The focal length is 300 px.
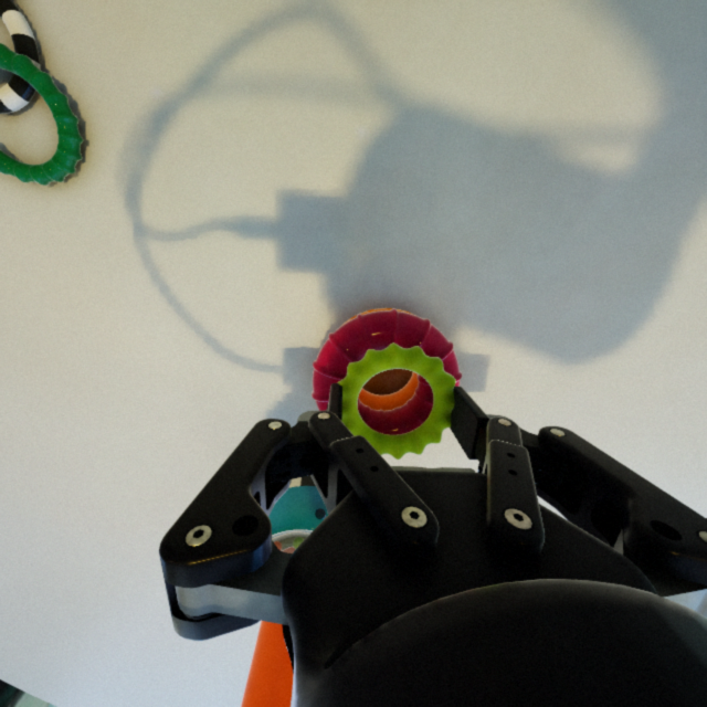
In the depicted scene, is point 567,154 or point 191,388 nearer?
point 567,154

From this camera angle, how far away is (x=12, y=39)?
0.16m

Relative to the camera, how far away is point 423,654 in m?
0.04

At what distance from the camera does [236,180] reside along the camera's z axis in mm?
186

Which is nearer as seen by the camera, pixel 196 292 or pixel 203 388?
pixel 196 292

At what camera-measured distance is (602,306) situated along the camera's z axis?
0.21 metres

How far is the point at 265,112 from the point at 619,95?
0.679ft

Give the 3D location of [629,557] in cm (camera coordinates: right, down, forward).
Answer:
(7.2, 5.3, 7.8)

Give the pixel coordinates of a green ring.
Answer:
(57,107)

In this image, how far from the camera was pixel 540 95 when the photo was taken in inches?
6.86

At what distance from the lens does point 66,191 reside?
18.7 cm

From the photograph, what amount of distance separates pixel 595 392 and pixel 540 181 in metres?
0.16

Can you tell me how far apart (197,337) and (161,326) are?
0.03m

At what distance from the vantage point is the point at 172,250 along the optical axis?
7.81 inches

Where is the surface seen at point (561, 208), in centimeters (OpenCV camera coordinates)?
(13.5, -9.4, 19.3)

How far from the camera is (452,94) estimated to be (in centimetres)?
17.4

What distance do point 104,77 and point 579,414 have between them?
390mm
